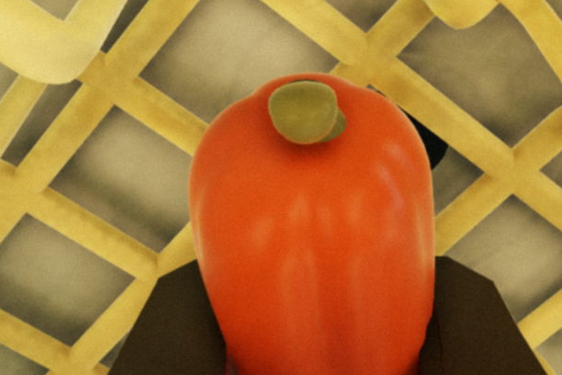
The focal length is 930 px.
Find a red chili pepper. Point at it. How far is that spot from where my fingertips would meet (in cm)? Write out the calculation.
Where the fingertips would meet: pixel (320, 317), depth ≈ 13.1 cm
Red chili pepper: pixel (345, 215), depth ≈ 9.1 cm
Ahead = object depth − fingertip depth = 9.1 − 13.1 = -4.0 cm
Right of the fingertips ≈ 0.2 cm
Down from the fingertips ≈ -1.6 cm
Straight-line distance = √(ahead² + right² + down²) = √((-4.0)² + 0.2² + (-1.6)²) = 4.3 cm
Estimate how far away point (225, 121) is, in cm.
9.7
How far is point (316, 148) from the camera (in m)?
0.093
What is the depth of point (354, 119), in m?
0.095
